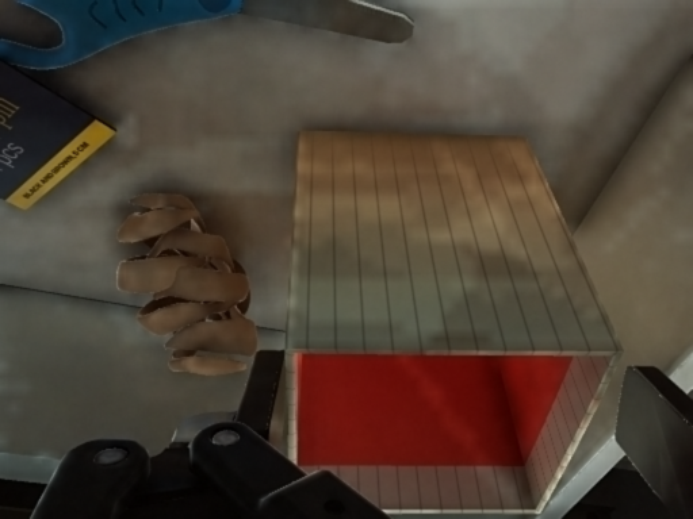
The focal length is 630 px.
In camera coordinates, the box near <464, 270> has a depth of 0.147 m.
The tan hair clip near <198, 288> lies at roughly 0.193 m from the camera.
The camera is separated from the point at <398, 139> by 0.190 m.
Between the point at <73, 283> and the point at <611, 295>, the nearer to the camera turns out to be the point at <611, 295>.
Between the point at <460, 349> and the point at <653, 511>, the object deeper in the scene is the point at <653, 511>.
